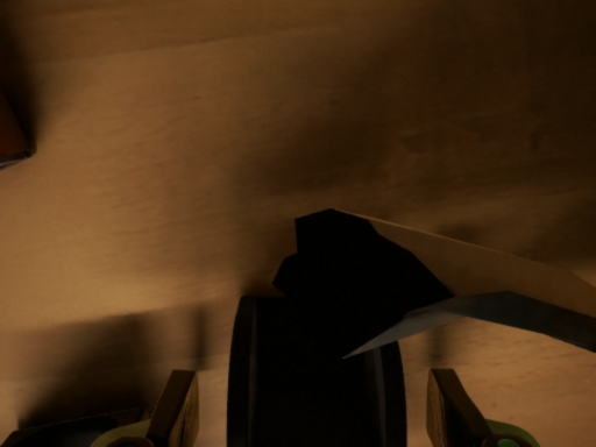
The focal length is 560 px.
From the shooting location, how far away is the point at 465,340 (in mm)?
182

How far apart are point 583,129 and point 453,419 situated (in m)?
0.095

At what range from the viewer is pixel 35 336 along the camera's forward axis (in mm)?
179

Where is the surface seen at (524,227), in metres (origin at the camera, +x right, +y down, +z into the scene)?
(0.071, 0.001, 0.175)

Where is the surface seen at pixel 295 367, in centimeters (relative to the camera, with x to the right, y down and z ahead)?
(-0.1, 4.6, 17.9)

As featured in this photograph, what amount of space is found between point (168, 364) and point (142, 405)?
0.055 feet

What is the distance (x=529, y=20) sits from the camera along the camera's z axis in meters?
0.163

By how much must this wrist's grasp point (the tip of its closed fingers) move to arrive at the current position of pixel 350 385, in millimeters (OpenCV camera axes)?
(13, 1, 6)

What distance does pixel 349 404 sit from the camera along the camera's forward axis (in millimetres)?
172

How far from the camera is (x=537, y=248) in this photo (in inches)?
6.94

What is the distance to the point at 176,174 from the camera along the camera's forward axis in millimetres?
170

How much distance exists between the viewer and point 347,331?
2.0 cm

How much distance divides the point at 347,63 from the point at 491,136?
0.160 feet

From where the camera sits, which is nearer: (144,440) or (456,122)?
(144,440)

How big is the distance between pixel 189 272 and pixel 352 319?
160mm

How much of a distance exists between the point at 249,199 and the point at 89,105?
5.5 centimetres

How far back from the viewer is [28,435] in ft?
0.581

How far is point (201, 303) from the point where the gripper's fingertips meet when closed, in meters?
0.044

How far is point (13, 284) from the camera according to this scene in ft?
0.575

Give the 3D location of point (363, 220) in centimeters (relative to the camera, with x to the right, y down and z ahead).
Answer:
(0.3, 0.0, 2.1)

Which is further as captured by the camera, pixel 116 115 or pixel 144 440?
pixel 116 115

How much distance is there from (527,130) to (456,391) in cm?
8.0

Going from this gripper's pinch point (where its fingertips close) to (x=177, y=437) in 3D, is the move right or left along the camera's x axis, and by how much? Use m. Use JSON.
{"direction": "left", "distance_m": 0.035}

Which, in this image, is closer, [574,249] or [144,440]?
[144,440]
